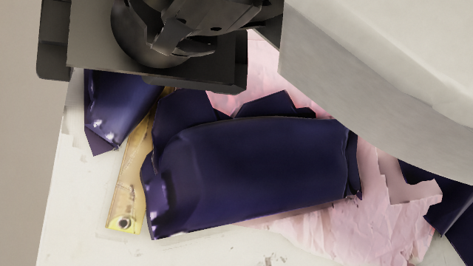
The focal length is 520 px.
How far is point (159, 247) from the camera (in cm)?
42.8
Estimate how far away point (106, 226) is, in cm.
41.0
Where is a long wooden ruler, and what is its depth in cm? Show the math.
Pixel: (120, 208)
Edges: (121, 231), (153, 106)
Size in pixels = sqrt((153 - 121)**2 + (231 - 106)**2) = 129 px
True size ~ 10.8 cm
Depth = focal length * true size / size in pixels = 520 * 10.8 / 129 = 43.5 cm
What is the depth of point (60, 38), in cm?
31.7
